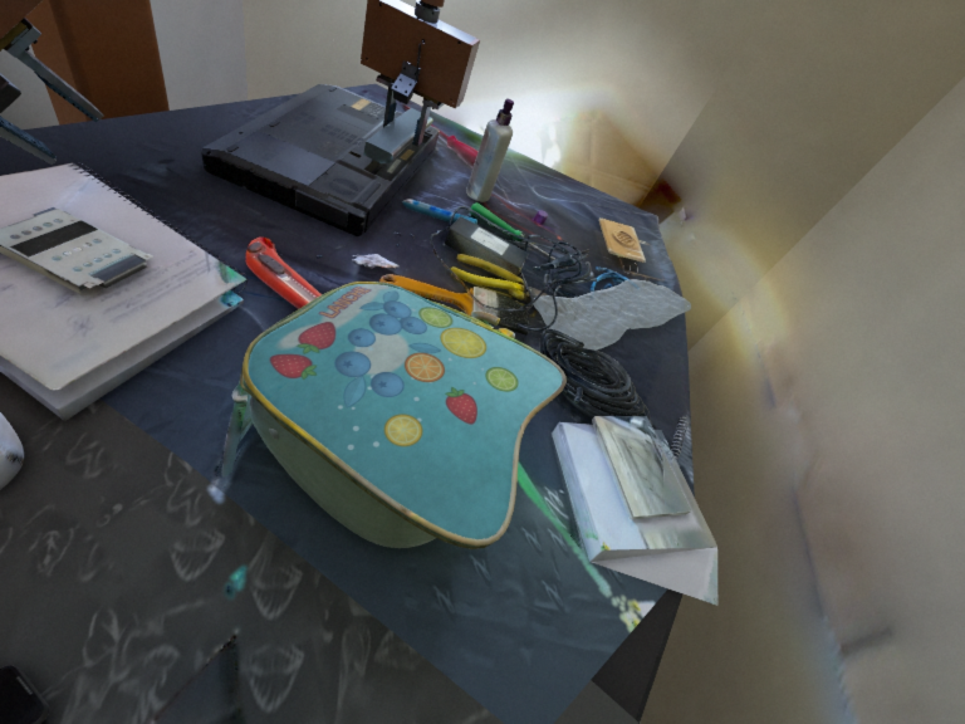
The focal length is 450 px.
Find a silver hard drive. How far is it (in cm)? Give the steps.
Pixel: (55, 246)
Edge pixels: (14, 223), (124, 278)
Apparent span = √((124 − 14)² + (278 − 223)²) = 123 px
True span ≈ 11.5 cm
Distance = focal length × true span / apparent span = 450 × 11.5 / 123 = 42.1 cm
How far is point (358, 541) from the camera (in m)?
0.406
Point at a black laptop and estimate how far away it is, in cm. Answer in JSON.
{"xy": [336, 199], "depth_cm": 65.0}
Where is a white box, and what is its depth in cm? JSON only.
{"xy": [684, 543], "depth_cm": 48.8}
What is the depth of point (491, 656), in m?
0.382
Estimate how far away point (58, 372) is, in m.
0.377
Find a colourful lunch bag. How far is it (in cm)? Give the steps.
Pixel: (380, 441)
Edge pixels: (245, 353), (517, 462)
Apparent span = √((517 − 245)² + (462 − 353)²) = 293 px
True span ≈ 21.7 cm
Distance = focal length × true span / apparent span = 450 × 21.7 / 293 = 33.3 cm
